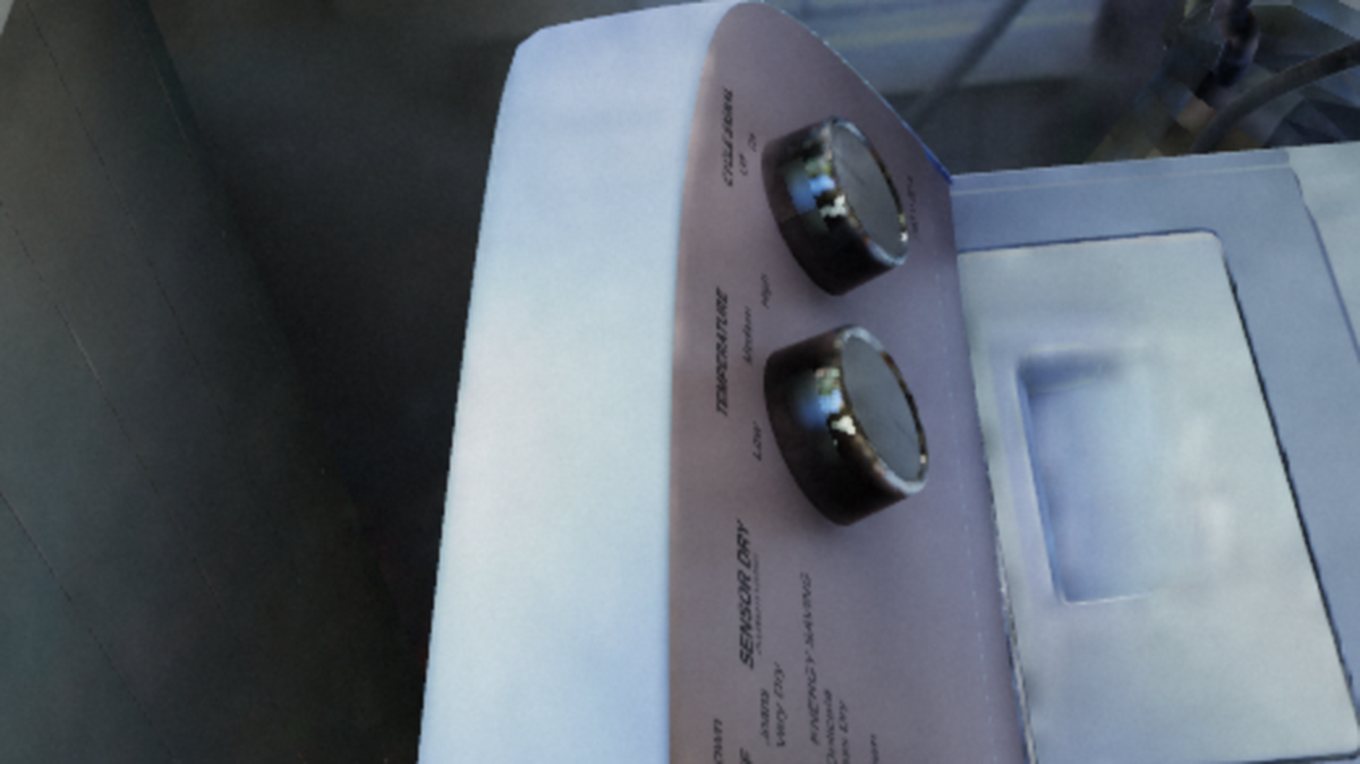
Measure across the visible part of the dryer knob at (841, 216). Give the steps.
True size: about 5.0 cm
Opposite edges: (797, 128), (873, 279)
Size in the image = sqrt((873 - 797)^2 + (279 - 128)^2) = 169 px
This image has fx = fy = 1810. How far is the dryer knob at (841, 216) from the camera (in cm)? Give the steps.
Depth = focal length * true size / size in the image = 1810 * 5.0 / 169 = 53.6 cm
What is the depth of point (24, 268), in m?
0.639
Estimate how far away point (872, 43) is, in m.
0.841
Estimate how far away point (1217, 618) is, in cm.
57.5
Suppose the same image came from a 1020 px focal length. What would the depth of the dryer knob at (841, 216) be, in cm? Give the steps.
Depth = focal length * true size / size in the image = 1020 * 5.0 / 169 = 30.2 cm
